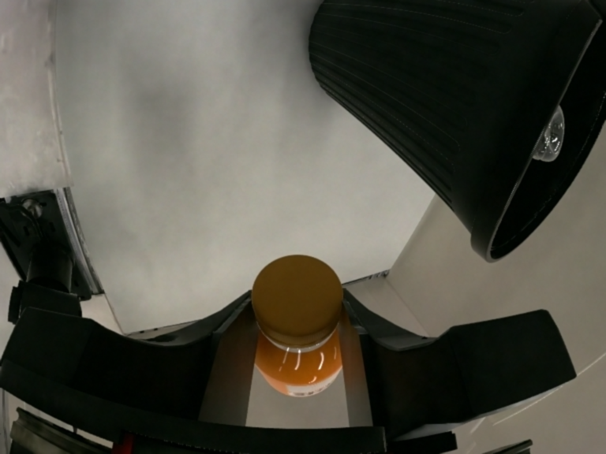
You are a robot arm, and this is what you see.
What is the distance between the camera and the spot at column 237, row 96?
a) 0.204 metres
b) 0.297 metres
b)
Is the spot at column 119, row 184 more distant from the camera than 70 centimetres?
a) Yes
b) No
b)
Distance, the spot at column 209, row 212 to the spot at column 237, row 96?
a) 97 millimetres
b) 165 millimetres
b)
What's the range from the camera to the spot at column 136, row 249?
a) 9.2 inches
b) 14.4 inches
b)
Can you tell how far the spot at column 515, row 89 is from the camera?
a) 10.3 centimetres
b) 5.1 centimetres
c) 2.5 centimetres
a)
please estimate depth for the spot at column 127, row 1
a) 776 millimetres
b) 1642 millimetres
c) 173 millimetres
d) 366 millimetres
c)
